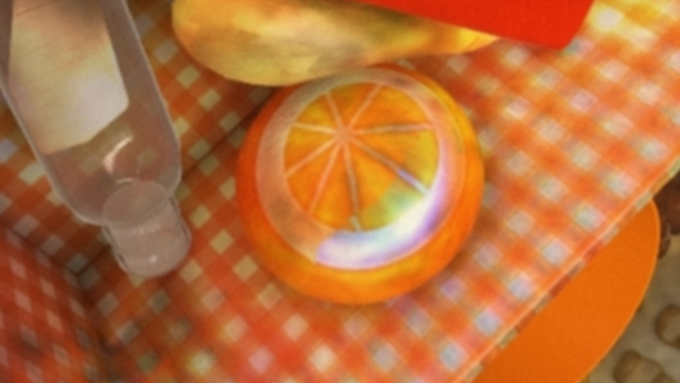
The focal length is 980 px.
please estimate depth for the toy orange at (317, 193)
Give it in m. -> 0.201
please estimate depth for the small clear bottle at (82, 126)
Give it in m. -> 0.205
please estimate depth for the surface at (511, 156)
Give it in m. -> 0.229
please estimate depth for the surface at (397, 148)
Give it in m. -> 0.203
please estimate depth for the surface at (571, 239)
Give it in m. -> 0.214
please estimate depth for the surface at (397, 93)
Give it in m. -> 0.210
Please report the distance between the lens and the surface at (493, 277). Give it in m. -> 0.217
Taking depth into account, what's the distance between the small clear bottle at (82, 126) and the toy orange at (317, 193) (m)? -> 0.051
